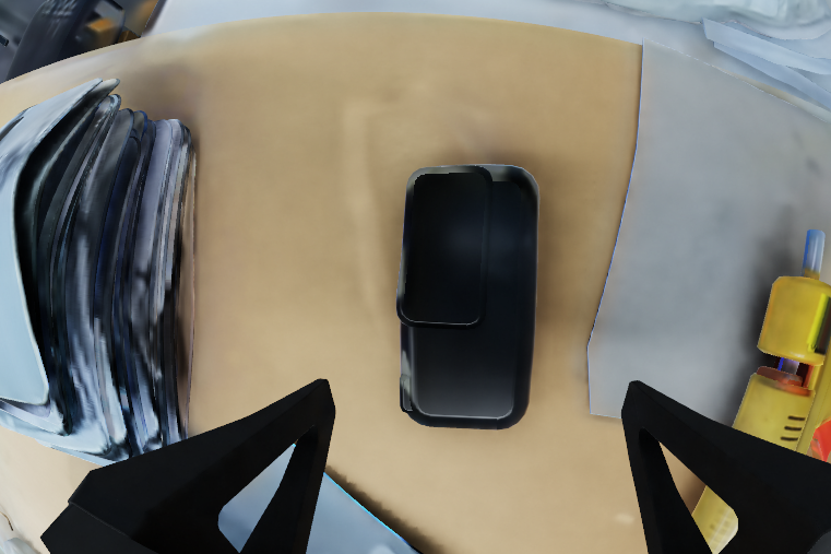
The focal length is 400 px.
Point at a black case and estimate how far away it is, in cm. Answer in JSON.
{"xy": [476, 242], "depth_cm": 15.3}
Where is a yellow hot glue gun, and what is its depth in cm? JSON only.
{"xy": [800, 379], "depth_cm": 13.7}
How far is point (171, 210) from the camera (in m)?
0.17
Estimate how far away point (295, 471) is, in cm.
8.8
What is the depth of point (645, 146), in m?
0.18
